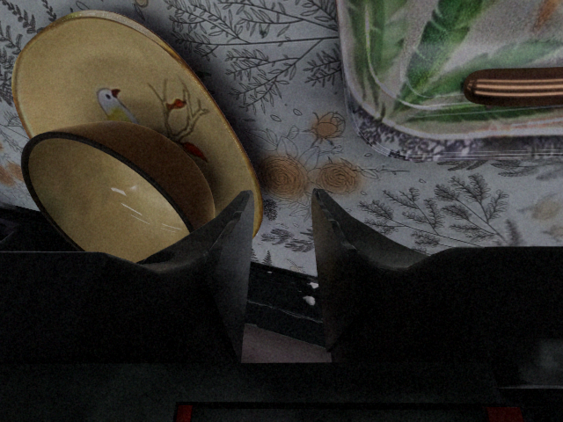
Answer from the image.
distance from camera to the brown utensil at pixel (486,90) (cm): 15.3
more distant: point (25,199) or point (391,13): point (25,199)
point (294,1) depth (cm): 16.6
